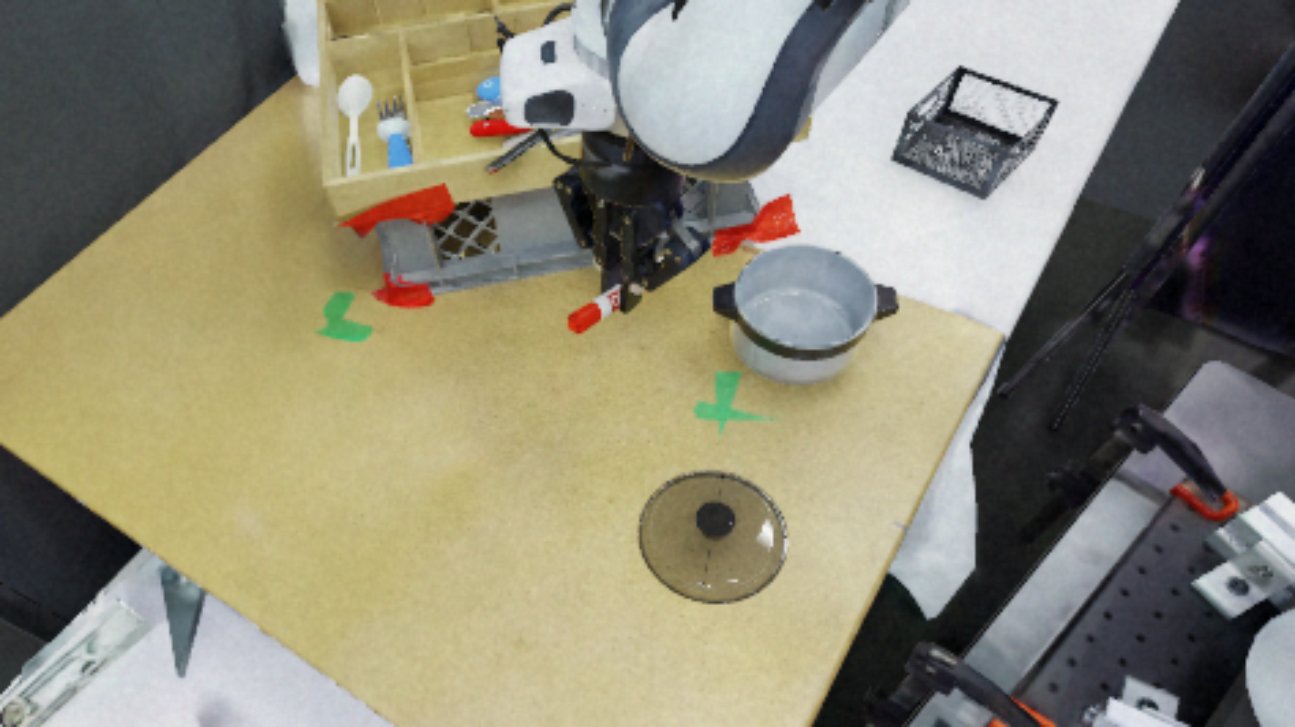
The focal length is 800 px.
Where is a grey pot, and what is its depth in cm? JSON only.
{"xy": [810, 307], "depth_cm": 78.4}
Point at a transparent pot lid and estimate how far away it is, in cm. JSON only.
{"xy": [695, 553], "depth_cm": 64.6}
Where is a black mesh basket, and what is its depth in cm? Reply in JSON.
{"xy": [919, 165], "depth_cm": 86.1}
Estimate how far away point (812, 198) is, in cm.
85.6
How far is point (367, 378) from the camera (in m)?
0.787
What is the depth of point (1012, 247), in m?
0.805
